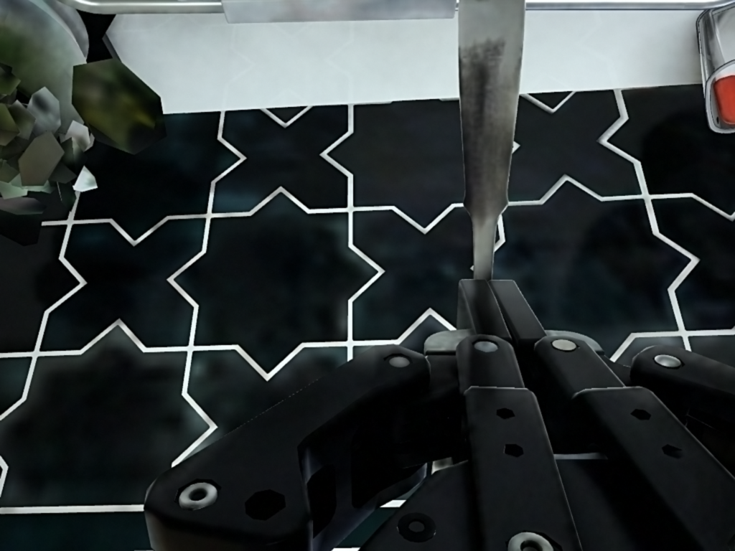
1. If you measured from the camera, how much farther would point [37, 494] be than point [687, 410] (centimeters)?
roughly 25.1 cm
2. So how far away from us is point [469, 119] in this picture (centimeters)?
roughly 16.7 cm
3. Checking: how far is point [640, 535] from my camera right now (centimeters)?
roughly 8.0 cm
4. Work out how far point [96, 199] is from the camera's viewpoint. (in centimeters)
roughly 47.0 cm
